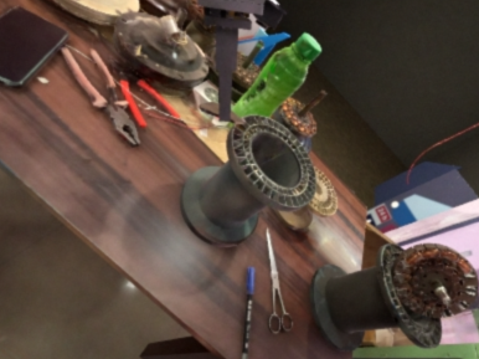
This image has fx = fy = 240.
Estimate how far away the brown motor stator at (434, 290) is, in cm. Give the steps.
True size ≈ 12.7 cm
Edge pixels: (434, 243), (434, 318)
Size in the image = 318 - 243 = 75 px
Distance = focal length · true size / size in the image = 240 · 12.7 / 75 = 40.6 cm
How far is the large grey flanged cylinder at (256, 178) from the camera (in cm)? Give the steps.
True size ≈ 23.1 cm
Edge pixels: (198, 237), (296, 138)
Size in the image = √((296 - 198)² + (237 - 138)²) = 139 px
Distance = focal length · true size / size in the image = 240 · 23.1 / 139 = 39.9 cm
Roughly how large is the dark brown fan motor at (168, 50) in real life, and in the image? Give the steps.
True size ≈ 18.3 cm
Edge pixels: (119, 55), (199, 47)
Size in the image = √((199 - 119)² + (55 - 47)²) = 80 px
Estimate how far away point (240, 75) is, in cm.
57.4
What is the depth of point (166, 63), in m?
0.471
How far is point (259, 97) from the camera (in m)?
0.502
